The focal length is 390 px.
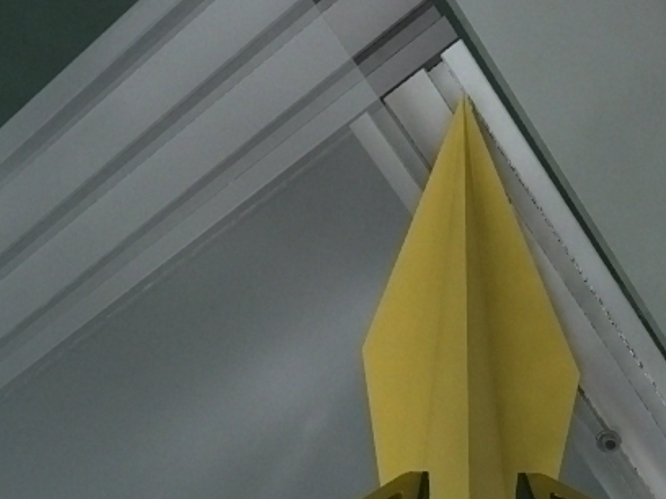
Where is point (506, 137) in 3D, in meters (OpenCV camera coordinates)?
(0.078, -0.047, 0.153)

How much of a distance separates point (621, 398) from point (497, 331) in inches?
2.78

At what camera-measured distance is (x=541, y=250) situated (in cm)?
15.4

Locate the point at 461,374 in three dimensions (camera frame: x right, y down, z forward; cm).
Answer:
(5.3, 4.8, 13.8)

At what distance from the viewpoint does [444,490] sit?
0.15 meters

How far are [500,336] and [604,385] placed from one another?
0.06m

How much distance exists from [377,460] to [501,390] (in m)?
0.07

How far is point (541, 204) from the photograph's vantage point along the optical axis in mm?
151

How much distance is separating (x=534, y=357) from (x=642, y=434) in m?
0.07

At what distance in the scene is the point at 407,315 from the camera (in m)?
0.18

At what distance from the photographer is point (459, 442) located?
0.14 meters

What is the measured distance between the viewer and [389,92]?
17.0 cm

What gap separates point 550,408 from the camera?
6.21 inches

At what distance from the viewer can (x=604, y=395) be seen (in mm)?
151
